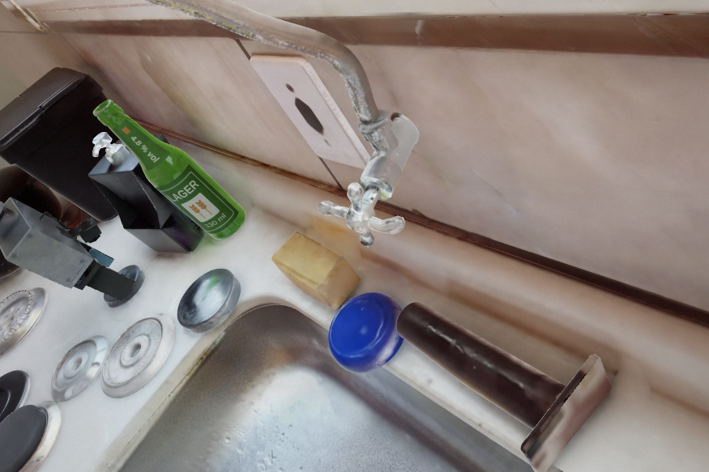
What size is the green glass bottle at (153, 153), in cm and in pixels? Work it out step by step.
Physical size ≈ 24.2 cm
Edge pixels: (101, 103), (235, 232)
Size in the image = sqrt((235 - 101)^2 + (232 - 103)^2) = 186 px
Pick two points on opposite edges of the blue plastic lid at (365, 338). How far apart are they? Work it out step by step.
Physical size ≈ 7.8 cm
Edge pixels: (364, 293), (366, 372)
Size in the image = sqrt((366 - 364)^2 + (372 - 293)^2) = 79 px
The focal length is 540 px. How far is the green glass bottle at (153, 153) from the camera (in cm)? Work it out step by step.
Distance = focal length * physical size / size in the image = 540 * 24.2 / 186 = 70.3 cm
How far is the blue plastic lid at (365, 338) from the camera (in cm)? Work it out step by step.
Distance = focal length * physical size / size in the image = 540 * 7.8 / 79 = 53.3 cm
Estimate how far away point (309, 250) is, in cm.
58.9
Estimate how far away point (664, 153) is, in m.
0.26
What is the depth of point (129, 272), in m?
0.78
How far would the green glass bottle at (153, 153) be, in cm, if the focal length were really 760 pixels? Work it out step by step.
Distance = focal length * physical size / size in the image = 760 * 24.2 / 186 = 98.9 cm
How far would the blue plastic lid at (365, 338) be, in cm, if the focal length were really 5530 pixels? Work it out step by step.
Distance = focal length * physical size / size in the image = 5530 * 7.8 / 79 = 546.0 cm
